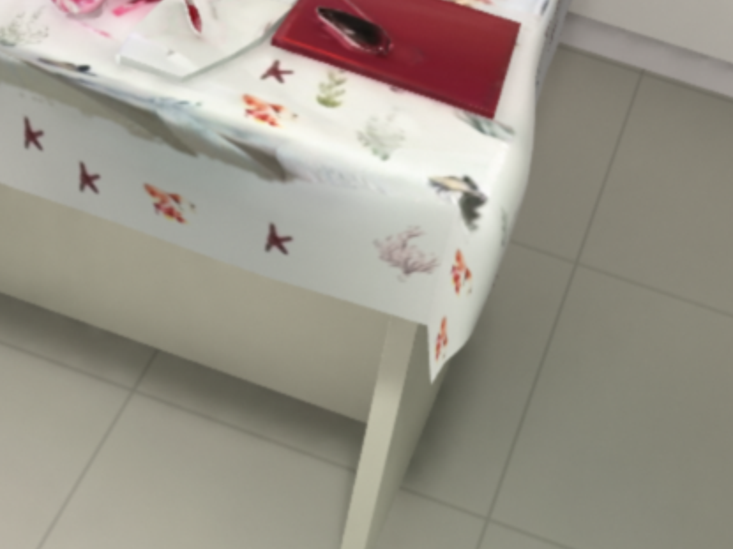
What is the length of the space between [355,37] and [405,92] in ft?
0.25

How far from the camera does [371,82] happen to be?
147.0cm

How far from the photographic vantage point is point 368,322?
90.95 inches

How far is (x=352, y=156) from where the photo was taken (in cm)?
139.3

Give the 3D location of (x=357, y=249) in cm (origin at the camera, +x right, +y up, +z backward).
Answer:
(-0.9, 2.5, -144.8)

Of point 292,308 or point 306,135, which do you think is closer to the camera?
point 306,135

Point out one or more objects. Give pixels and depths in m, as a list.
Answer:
- red notebook [440,53]: 1.498 m

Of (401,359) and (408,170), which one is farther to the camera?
(401,359)

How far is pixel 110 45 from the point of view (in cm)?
145.6

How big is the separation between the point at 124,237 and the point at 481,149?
107.1cm

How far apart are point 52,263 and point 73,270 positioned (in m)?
0.04

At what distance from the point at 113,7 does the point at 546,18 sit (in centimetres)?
46.3

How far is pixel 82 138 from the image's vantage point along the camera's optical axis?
1460 mm

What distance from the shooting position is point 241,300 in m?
2.38

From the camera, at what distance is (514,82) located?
1499 millimetres

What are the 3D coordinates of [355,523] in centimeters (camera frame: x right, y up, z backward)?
(-1.5, -35.8, -209.9)

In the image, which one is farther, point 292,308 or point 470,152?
point 292,308

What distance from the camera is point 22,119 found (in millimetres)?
1472
